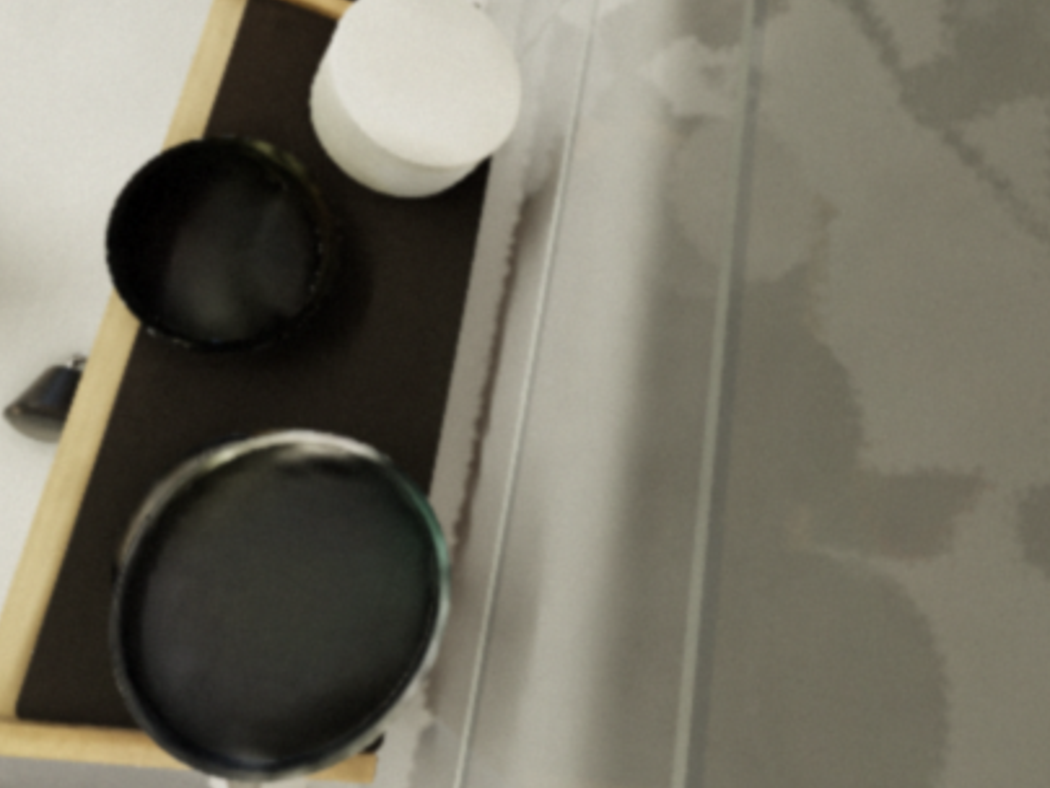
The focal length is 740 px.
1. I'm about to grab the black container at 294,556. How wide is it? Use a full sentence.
The real width of the black container at 294,556 is roughly 67 millimeters.
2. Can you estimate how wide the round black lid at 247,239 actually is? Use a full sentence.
The round black lid at 247,239 is approximately 70 millimeters in width.
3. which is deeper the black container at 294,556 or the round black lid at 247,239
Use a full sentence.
Looking at the black container at 294,556 and the round black lid at 247,239, the one further back is the round black lid.
